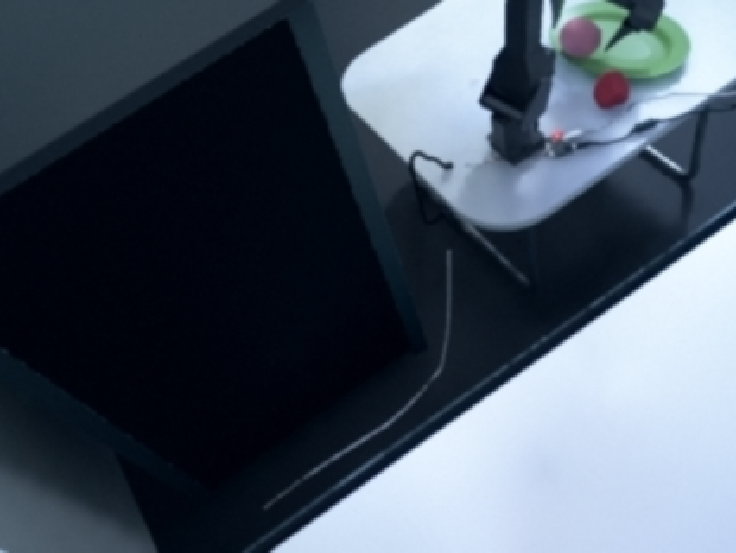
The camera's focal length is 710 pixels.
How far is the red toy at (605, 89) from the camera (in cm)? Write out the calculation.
Actual size ≈ 5.5 cm
Edge pixels: (592, 89), (630, 89)
Size in the image = 630 − 592 = 38 px
Depth = focal length × actual size / size in the image = 710 × 5.5 / 38 = 102.8 cm
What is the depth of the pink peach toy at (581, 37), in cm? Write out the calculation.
Actual size ≈ 6.6 cm
Edge pixels: (561, 28), (599, 46)
Size in the image = √((599 − 561)² + (46 − 28)²) = 42 px
Depth = focal length × actual size / size in the image = 710 × 6.6 / 42 = 111.6 cm
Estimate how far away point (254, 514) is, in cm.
124.2
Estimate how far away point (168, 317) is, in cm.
89.2
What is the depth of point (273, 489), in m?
1.257
